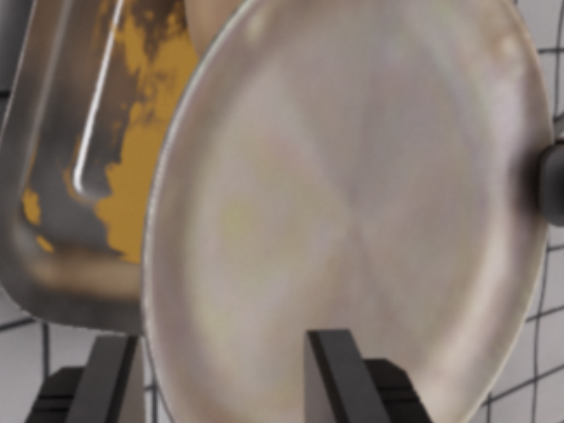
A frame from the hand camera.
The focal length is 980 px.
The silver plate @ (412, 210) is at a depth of 259 mm.
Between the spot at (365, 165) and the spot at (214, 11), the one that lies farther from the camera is the spot at (214, 11).
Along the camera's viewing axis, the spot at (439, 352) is 276 mm out.
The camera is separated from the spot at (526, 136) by 278 mm.
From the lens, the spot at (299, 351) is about 241 mm away.
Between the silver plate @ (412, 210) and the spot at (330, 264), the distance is 30 mm.
